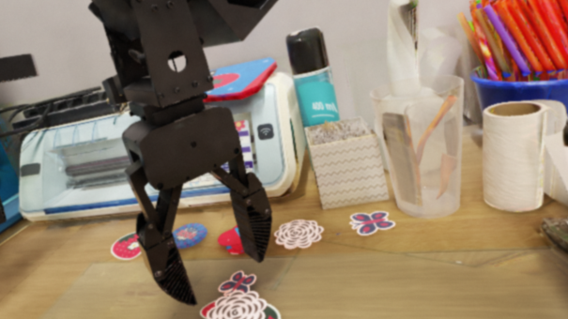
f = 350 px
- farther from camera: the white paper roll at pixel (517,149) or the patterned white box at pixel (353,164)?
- the patterned white box
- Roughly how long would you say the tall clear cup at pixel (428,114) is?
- ~15.8 cm
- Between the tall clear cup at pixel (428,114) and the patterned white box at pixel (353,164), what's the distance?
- ~11.5 cm
